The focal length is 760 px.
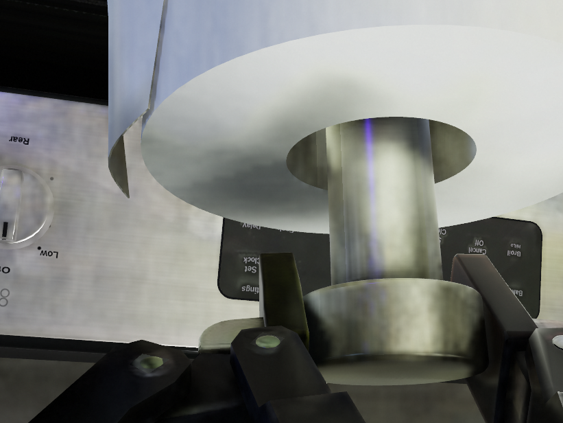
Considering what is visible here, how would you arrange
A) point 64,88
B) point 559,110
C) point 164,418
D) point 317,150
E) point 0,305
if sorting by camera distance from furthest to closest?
point 64,88, point 0,305, point 317,150, point 559,110, point 164,418

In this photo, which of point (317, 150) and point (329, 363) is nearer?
point (329, 363)

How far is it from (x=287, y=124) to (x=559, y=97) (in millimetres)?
50

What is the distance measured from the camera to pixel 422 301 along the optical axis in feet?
0.432

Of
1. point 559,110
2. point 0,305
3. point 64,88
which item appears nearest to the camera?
point 559,110

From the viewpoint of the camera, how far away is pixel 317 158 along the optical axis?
0.178 metres

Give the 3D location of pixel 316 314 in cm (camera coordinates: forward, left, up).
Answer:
(13.8, -0.6, -1.9)

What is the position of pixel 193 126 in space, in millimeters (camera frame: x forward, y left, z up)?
(145, 17, 16)

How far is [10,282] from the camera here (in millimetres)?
472

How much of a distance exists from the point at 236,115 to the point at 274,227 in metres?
0.066

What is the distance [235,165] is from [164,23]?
0.035 meters

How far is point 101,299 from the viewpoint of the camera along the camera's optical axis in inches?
19.06

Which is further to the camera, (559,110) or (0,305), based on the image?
(0,305)

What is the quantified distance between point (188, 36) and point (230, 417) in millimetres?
65

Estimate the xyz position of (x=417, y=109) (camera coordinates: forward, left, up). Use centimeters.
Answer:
(14.0, -2.5, 1.9)

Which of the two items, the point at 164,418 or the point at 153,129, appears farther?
the point at 153,129

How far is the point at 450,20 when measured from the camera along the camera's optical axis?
0.114 m

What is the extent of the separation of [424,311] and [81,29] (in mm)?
507

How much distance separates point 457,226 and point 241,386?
458 millimetres

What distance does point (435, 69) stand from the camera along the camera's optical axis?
0.415 ft

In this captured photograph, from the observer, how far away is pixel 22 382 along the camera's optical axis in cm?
55.5

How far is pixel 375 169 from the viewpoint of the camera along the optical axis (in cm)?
14.8

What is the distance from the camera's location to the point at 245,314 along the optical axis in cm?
50.6
